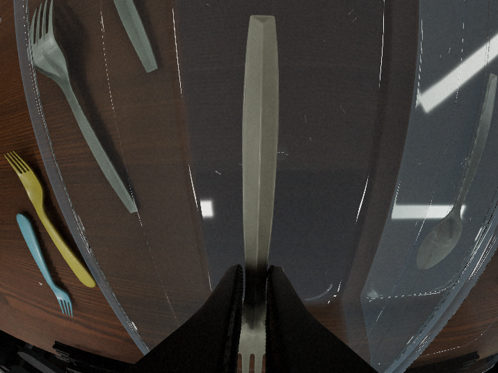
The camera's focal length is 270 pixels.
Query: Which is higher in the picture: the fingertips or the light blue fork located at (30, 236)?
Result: The light blue fork located at (30, 236) is higher in the picture.
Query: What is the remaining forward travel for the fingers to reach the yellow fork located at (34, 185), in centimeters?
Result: Something like 8.3 centimeters.
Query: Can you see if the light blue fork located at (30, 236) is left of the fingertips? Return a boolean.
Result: True
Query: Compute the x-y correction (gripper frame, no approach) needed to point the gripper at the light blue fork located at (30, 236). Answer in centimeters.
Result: Shift 22.2 centimeters left and 5.6 centimeters down.
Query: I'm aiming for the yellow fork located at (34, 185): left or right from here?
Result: Left, I think.
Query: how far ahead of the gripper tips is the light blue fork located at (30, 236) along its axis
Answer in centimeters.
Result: The light blue fork located at (30, 236): 8.3 centimeters.
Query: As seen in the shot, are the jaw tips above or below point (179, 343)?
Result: The jaw tips appear above point (179, 343) in the shot.
